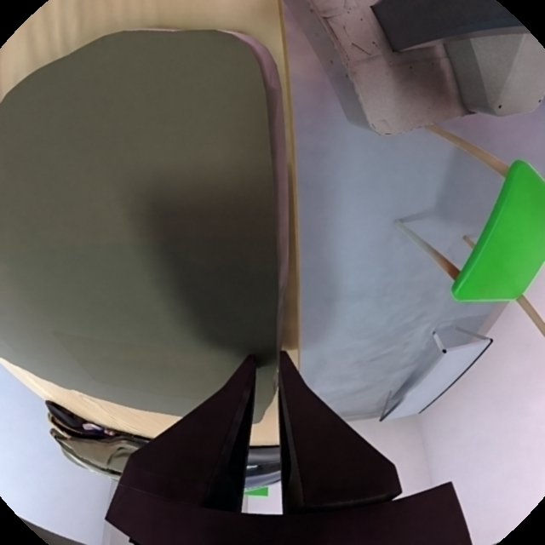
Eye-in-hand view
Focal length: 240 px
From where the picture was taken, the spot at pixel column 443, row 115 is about 391 mm away.
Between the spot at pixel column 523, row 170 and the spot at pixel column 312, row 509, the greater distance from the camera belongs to the spot at pixel column 523, row 170.
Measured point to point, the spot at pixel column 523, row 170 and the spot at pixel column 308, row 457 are 623 mm apart.
